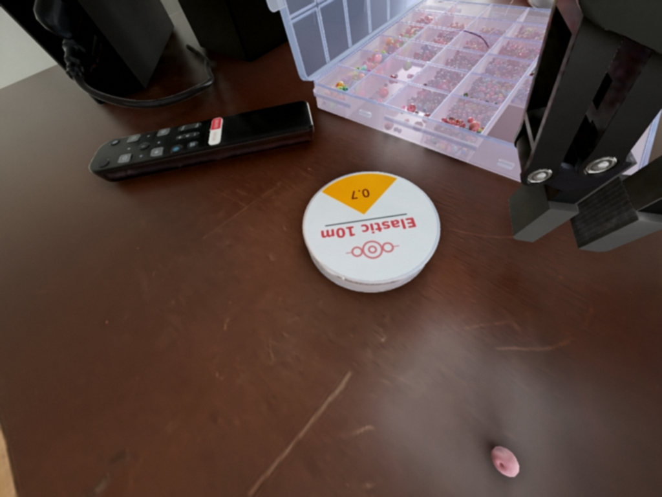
- d(the black power cable near (80,62), the white cord spool near (377,246)): 27.3 centimetres
- line length point (191,210) to the pale pink bead near (506,463): 18.6 centimetres
- which nearer the black remote control near (207,132) or point (613,242): point (613,242)
- Distance (point (613,242), the black remote control near (207,132)): 21.5 centimetres
